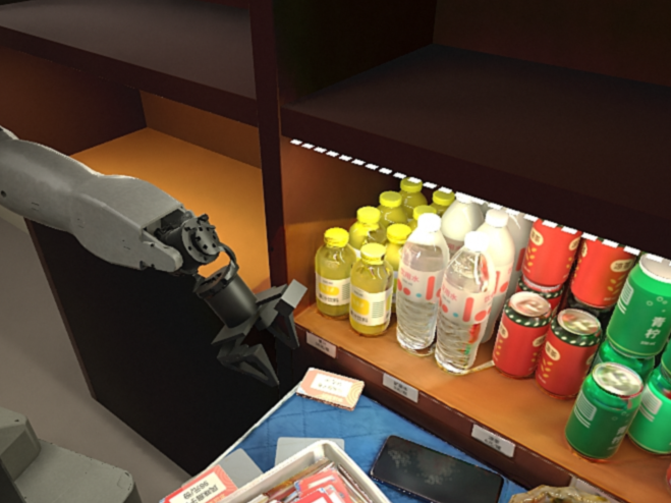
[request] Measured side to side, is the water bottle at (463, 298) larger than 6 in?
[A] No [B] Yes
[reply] A
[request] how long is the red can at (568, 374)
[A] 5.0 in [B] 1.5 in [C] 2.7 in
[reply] A
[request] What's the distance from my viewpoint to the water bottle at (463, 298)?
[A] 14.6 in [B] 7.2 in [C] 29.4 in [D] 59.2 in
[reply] C
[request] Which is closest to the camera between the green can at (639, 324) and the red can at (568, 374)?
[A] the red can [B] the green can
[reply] B
